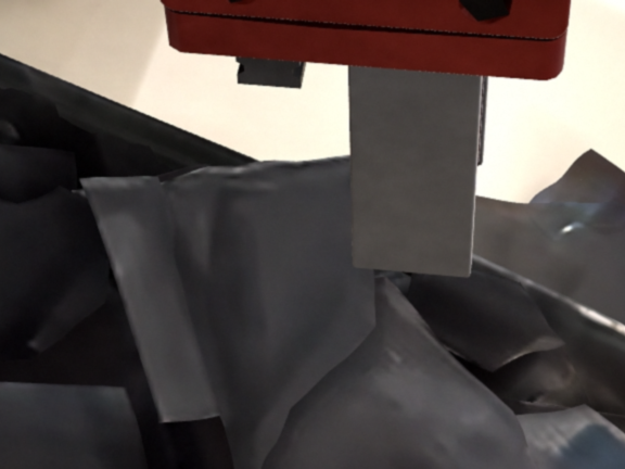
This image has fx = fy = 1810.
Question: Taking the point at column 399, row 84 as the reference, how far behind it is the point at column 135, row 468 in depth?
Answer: Around 82 millimetres

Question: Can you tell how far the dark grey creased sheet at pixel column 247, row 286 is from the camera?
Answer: Around 377 millimetres

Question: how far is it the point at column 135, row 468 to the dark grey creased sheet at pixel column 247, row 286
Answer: Around 45 millimetres

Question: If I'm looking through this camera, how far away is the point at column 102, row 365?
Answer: Around 427 millimetres

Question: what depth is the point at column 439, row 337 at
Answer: Around 417 millimetres

